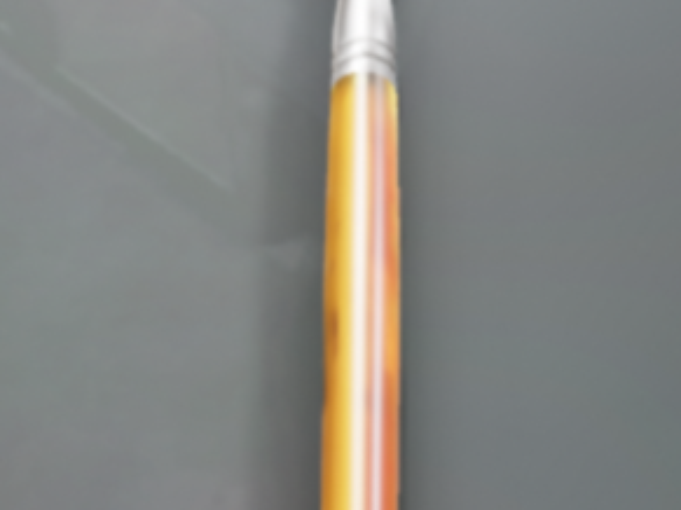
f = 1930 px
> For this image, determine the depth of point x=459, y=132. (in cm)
Approximately 26.1 cm.
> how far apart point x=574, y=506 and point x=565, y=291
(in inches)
Approximately 1.3 in.
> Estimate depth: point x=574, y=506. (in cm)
Approximately 21.7 cm.
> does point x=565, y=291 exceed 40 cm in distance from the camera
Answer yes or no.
No.
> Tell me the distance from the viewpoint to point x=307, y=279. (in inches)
Approximately 9.5 in.
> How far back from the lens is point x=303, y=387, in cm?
Approximately 23.0 cm.
